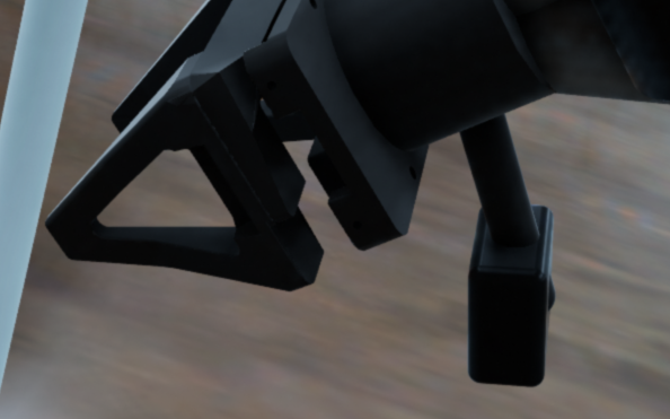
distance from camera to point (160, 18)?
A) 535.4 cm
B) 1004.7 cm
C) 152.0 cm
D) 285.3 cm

C

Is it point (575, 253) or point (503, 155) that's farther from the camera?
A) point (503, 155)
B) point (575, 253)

B

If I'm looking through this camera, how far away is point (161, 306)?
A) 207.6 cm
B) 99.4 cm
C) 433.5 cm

B

